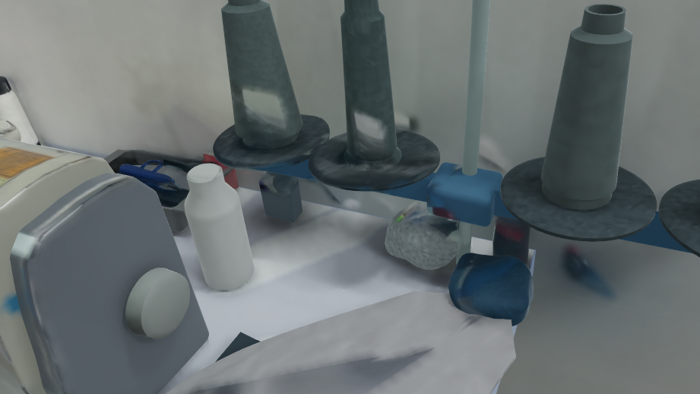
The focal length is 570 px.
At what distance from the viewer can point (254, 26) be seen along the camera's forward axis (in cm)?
59.0

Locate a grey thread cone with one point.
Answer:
[258, 115]

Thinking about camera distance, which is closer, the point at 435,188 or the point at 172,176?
the point at 435,188

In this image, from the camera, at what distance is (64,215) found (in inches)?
16.84

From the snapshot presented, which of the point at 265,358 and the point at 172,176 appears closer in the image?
the point at 265,358

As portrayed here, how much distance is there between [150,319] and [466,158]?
0.33m

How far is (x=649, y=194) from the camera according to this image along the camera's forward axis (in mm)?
519

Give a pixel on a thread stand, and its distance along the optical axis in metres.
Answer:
(491, 191), 0.566 metres

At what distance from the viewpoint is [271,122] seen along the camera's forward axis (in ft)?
2.08

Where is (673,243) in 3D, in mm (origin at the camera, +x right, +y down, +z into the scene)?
(298, 42, 510)

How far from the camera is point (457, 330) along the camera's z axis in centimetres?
55.4

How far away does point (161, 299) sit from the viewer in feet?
1.60

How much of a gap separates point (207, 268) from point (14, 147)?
23.6 cm

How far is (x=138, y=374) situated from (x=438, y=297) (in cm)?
29.7

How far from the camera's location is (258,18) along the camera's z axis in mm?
589

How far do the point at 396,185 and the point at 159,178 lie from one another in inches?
15.87

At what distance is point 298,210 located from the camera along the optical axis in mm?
769

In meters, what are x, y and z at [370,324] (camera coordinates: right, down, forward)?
(0.021, 0.126, 0.562)

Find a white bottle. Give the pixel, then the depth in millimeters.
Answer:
[220,270], 647 millimeters

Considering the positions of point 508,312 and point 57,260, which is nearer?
point 57,260
